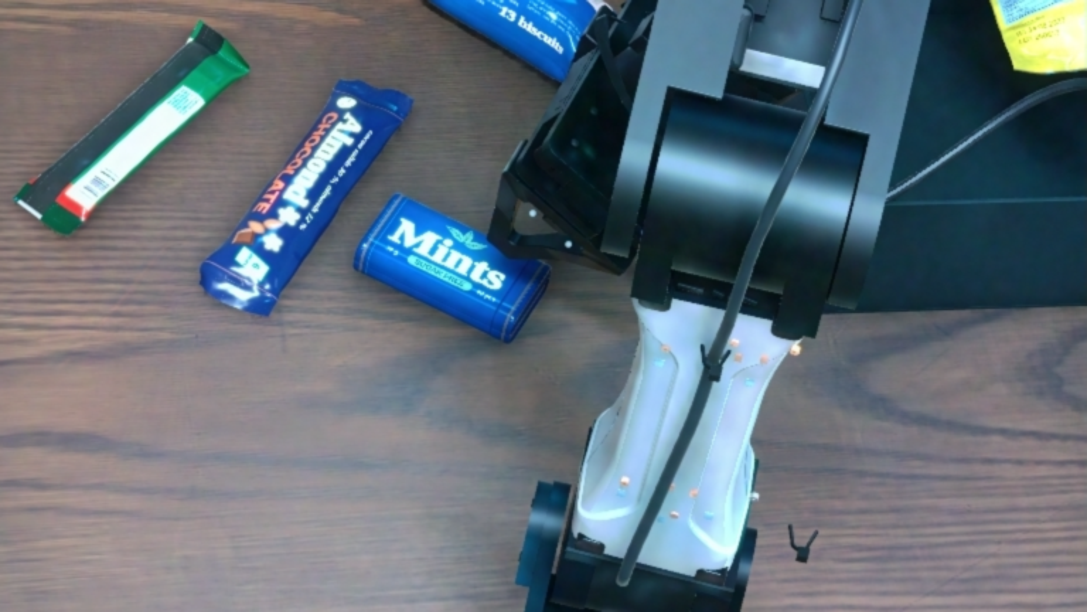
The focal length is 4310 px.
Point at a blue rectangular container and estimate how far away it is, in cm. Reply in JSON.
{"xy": [409, 228], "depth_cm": 193.3}
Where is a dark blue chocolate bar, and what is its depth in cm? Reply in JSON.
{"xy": [347, 128], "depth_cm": 197.1}
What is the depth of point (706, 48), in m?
1.45
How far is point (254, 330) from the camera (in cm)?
191.4
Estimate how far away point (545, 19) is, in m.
2.00
